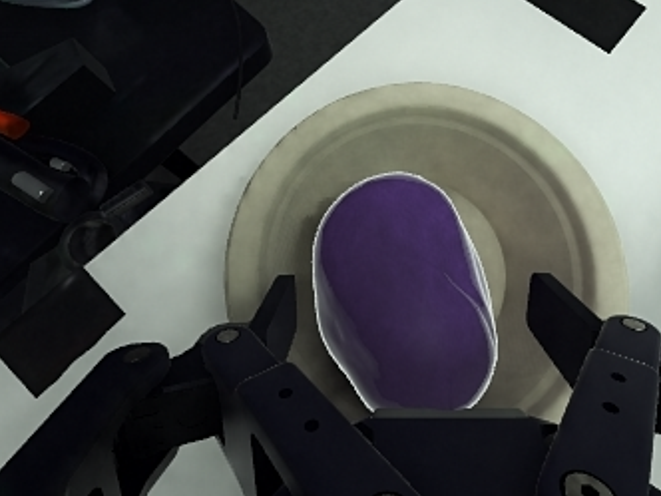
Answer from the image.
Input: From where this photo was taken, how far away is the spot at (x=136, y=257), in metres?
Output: ~0.194 m
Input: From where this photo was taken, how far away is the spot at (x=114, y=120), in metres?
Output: ~0.256 m
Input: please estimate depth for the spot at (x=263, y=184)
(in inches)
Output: ~6.0 in
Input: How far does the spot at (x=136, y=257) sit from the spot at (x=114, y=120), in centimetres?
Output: ~12.0 cm
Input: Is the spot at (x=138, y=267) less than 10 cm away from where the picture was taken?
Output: Nope
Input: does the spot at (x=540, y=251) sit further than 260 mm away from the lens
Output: Nope
